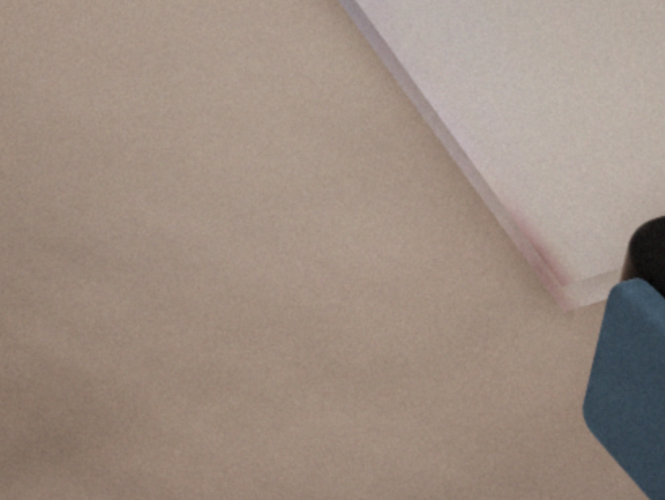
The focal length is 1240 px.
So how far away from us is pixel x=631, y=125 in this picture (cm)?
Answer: 16.0 cm.
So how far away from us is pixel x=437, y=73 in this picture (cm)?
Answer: 15.1 cm.
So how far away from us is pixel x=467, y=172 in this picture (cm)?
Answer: 17.0 cm.
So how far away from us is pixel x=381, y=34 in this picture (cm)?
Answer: 14.6 cm.
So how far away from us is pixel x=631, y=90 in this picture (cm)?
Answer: 15.5 cm.
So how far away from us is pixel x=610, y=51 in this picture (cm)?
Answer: 14.9 cm.
